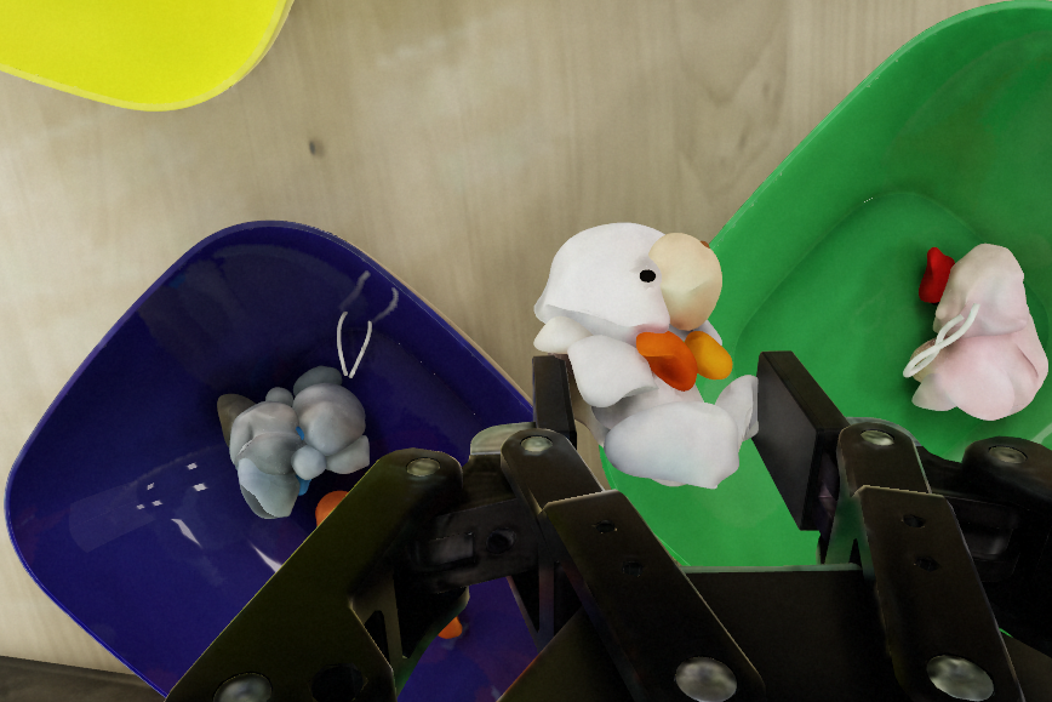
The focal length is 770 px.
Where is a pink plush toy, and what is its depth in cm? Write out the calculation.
Pixel: (995, 359)
Edges: (967, 413), (999, 246)
Size in pixels = √((999 − 967)² + (413 − 246)²) = 170 px
Physical size ≈ 6.0 cm
Depth = focal length × physical size / size in pixels = 770 × 6.0 / 170 = 27.2 cm
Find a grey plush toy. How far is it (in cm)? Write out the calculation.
Pixel: (259, 443)
Edges: (232, 462), (364, 422)
Size in pixels = √((364 − 232)² + (462 − 422)²) = 138 px
Physical size ≈ 5.4 cm
Depth = focal length × physical size / size in pixels = 770 × 5.4 / 138 = 30.1 cm
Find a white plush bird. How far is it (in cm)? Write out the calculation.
Pixel: (659, 422)
Edges: (600, 225), (685, 483)
Size in pixels = √((685 − 600)² + (483 − 225)²) = 272 px
Physical size ≈ 5.2 cm
Depth = focal length × physical size / size in pixels = 770 × 5.2 / 272 = 14.7 cm
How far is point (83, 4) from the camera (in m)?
0.269
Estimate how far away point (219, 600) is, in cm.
34.4
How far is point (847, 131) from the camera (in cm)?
25.0
